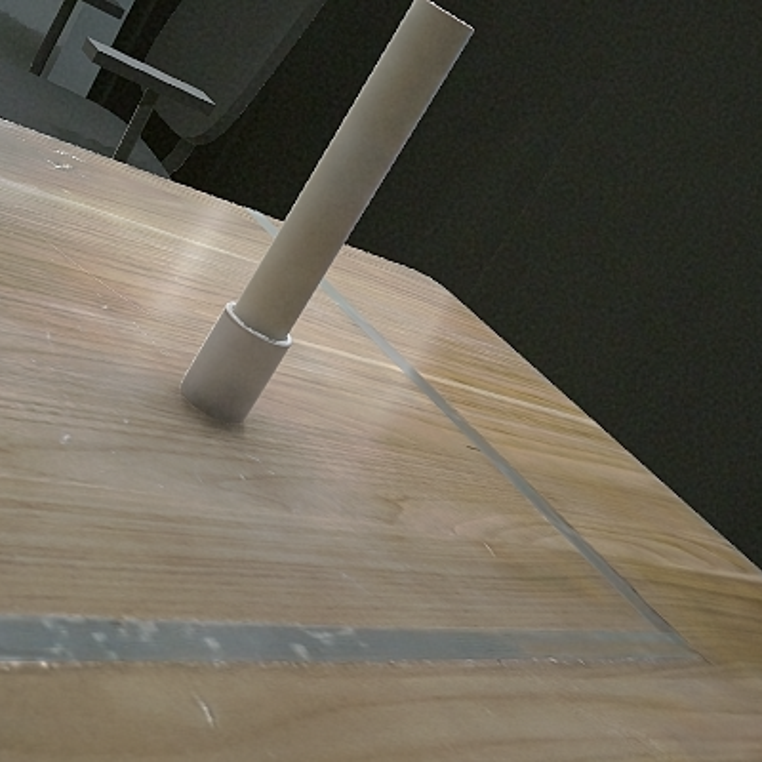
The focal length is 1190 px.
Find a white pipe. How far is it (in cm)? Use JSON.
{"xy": [410, 79], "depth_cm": 47.3}
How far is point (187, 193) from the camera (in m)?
0.84
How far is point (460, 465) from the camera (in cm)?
64.7
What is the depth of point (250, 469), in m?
0.50
